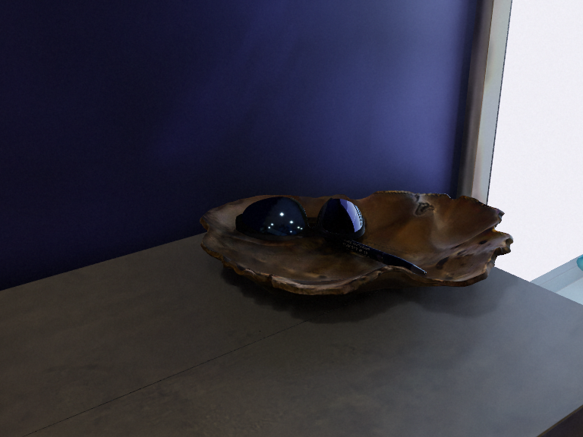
Seen from the camera, the sunglasses seen at (x=282, y=212) lies at a depth of 726 millimetres.
Weighing the spot at pixel (x=148, y=418) against the spot at pixel (x=562, y=317) for camera distance, the nearer is the spot at pixel (x=148, y=418).
Between the spot at pixel (x=126, y=405) and the spot at pixel (x=339, y=313), the one closer to the camera is the spot at pixel (x=126, y=405).
The range from the camera to the spot at pixel (x=212, y=62) is 812 millimetres.
The distance between the lens and the spot at pixel (x=159, y=409) is 537 millimetres.
As the crow flies, the sunglasses seen at (x=282, y=212) to the spot at pixel (x=159, y=409) is 255 millimetres.
A string stretched from the spot at pixel (x=339, y=313) to the spot at pixel (x=562, y=317) would measure 205 millimetres.
